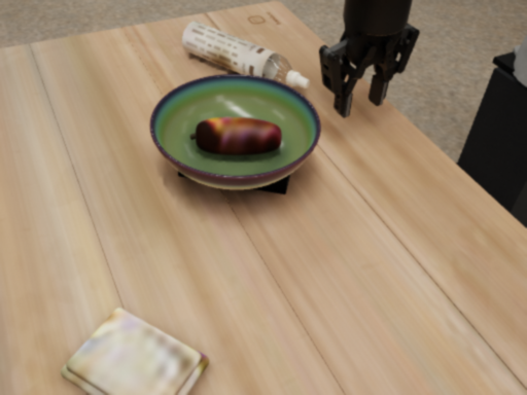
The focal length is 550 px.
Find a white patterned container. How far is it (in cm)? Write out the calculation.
Position in the image: (264, 58)
Endpoints: (232, 69), (243, 40)
Size in the image = √((243 - 232)² + (69 - 40)²) = 31 px
True size ≈ 4.7 cm
Distance = focal length × true size / size in the image = 550 × 4.7 / 31 = 83.4 cm
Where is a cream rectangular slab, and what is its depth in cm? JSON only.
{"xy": [133, 359], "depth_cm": 47.8}
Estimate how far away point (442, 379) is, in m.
0.50
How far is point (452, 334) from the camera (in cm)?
53.3
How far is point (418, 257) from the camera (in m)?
0.60
